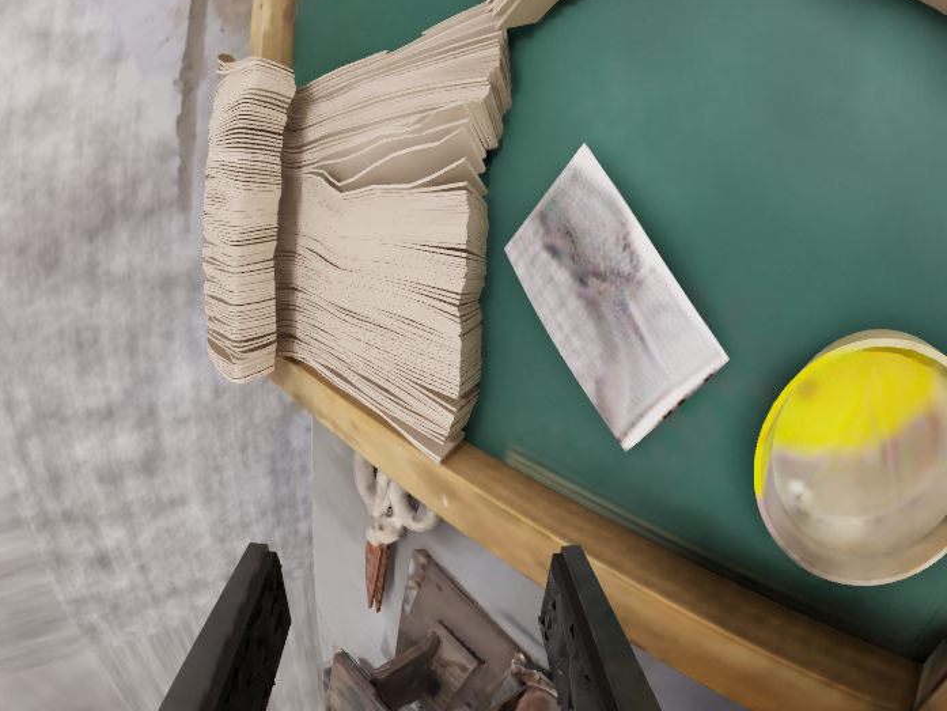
Question: Give the two-axis move, ignoring depth, that centers the gripper on the white card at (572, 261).
[A] left by 0.058 m, down by 0.057 m
[B] left by 0.058 m, up by 0.057 m
[C] right by 0.058 m, down by 0.057 m
[D] right by 0.058 m, up by 0.057 m
Answer: [D] right by 0.058 m, up by 0.057 m

Question: Give the lateral move that would center the gripper on the surface at (660, 4).
[A] left by 0.085 m
[B] right by 0.085 m
Answer: [B] right by 0.085 m

Question: Which way and how far, on each of its three axes, should the hand travel to reach the surface at (332, 2)?
[A] left by 0.062 m, up by 0.223 m, forward by 0.257 m
[B] left by 0.062 m, down by 0.223 m, forward by 0.257 m
[C] right by 0.062 m, down by 0.223 m, forward by 0.257 m
[D] right by 0.062 m, up by 0.223 m, forward by 0.257 m
Answer: [A] left by 0.062 m, up by 0.223 m, forward by 0.257 m

Question: How should the jaws travel relative to themselves to get to the surface at (629, 205)?
[A] left by 0.076 m, down by 0.079 m, forward by 0.094 m
[B] right by 0.076 m, down by 0.079 m, forward by 0.094 m
[C] left by 0.076 m, up by 0.079 m, forward by 0.094 m
[D] right by 0.076 m, up by 0.079 m, forward by 0.094 m
Answer: [D] right by 0.076 m, up by 0.079 m, forward by 0.094 m

Question: Project the fingertip-to-white card vector onto the approach axis: how long is it?
[A] 0.214 m
[B] 0.149 m
[C] 0.307 m
[D] 0.104 m
Answer: [D] 0.104 m

